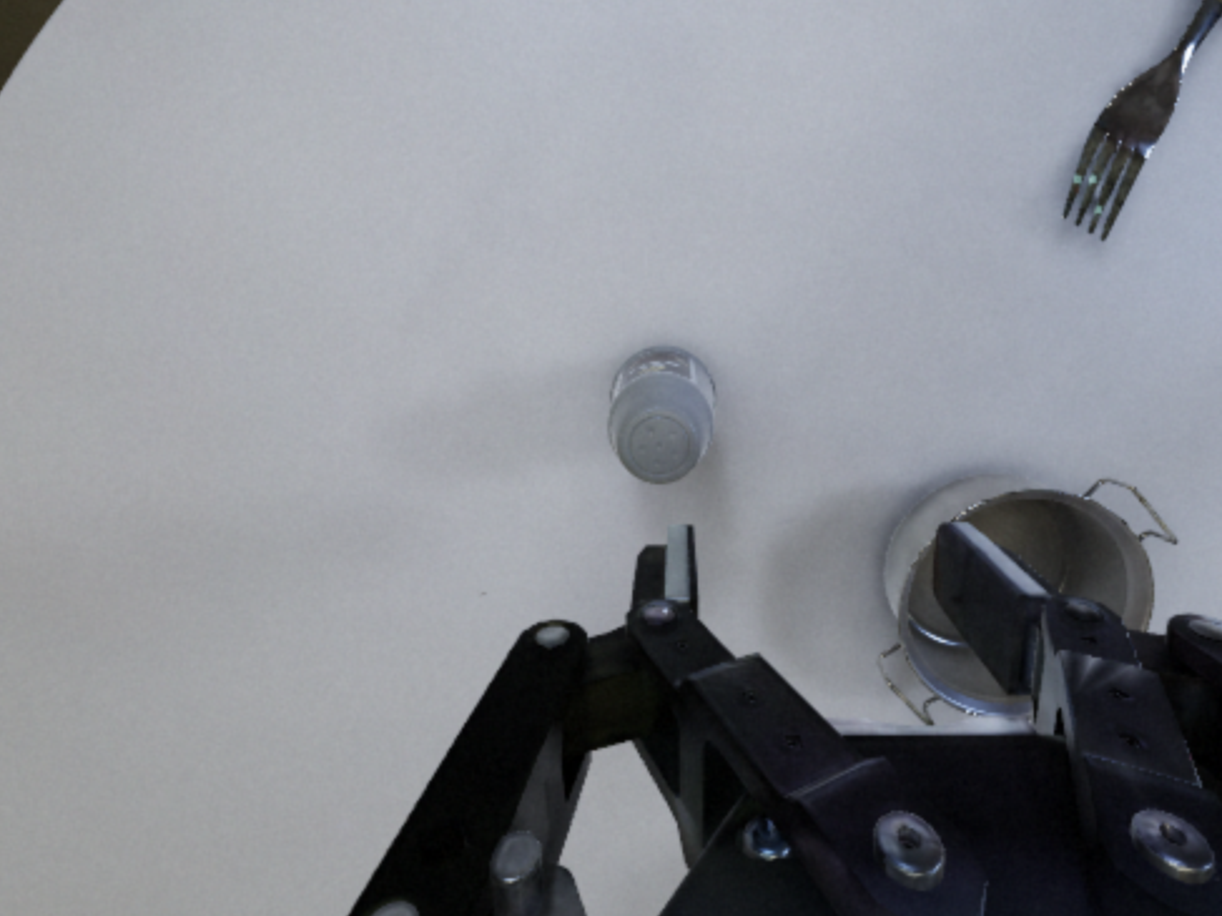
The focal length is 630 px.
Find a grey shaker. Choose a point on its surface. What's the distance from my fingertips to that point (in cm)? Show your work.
Where the fingertips would meet: pixel (809, 550), depth ~ 16.4 cm
Grey shaker: pixel (663, 400), depth ~ 20.3 cm
Forward = object depth - fingertip depth = 20.3 - 16.4 = 3.9 cm
Right of the fingertips ~ -3.9 cm
Down from the fingertips ~ -3.8 cm
Distance = sqrt(forward**2 + right**2 + down**2) = sqrt(3.9**2 + (-3.9)**2 + (-3.8)**2) = 6.7 cm
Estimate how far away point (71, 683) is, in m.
0.299
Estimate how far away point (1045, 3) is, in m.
0.241
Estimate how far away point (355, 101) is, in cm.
24.7
